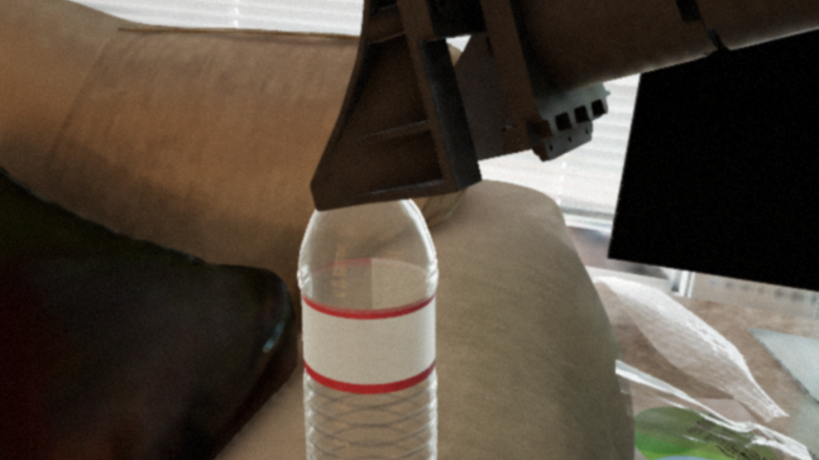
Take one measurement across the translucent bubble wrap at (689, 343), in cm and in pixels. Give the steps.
Actual size ~ 25.0 cm
Edge pixels: (603, 276), (782, 416)
Apparent size = sqrt((782 - 603)**2 + (416 - 276)**2) = 227 px
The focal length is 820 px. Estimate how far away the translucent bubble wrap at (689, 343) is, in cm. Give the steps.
Distance = focal length * actual size / apparent size = 820 * 25.0 / 227 = 90.3 cm
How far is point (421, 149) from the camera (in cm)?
29.7
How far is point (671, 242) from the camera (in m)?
0.873
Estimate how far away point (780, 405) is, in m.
0.829
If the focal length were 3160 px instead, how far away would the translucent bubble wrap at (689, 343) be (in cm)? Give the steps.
Distance = focal length * actual size / apparent size = 3160 * 25.0 / 227 = 348.0 cm
